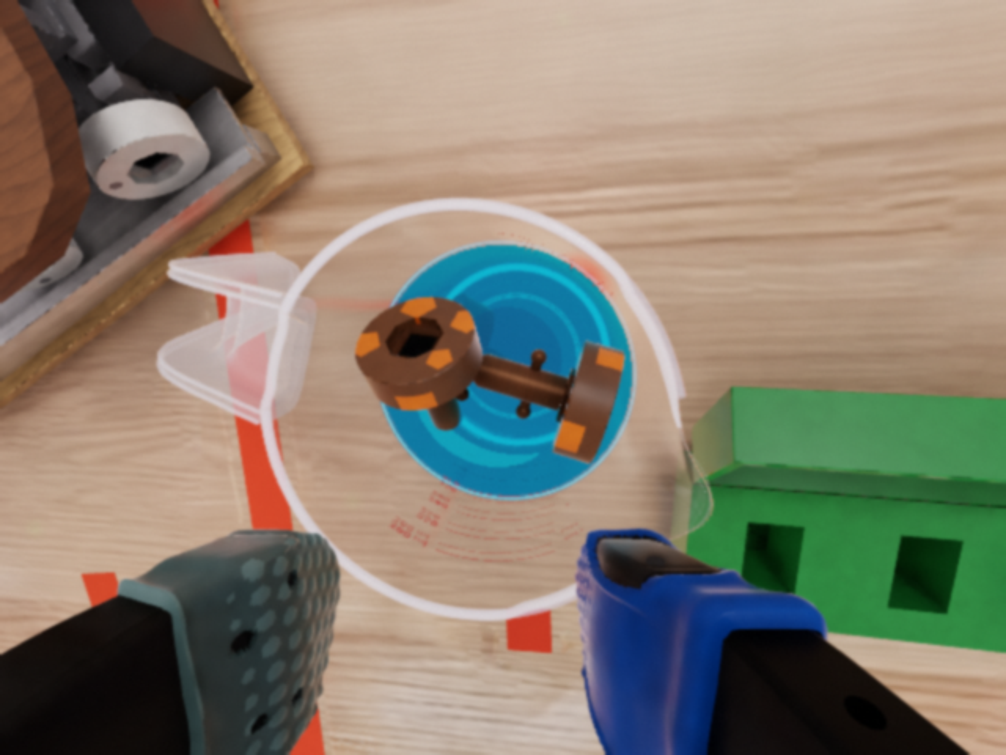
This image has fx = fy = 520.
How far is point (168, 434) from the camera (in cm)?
22.5
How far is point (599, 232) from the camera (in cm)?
17.6
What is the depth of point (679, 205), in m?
0.17
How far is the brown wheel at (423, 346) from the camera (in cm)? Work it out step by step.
Physical size ≈ 3.4 cm
Edges: (395, 408), (447, 298)
Size in the image = √((447 - 395)² + (408 - 298)²) = 122 px
Depth = focal length × physical size / size in the image = 520 × 3.4 / 122 = 14.5 cm
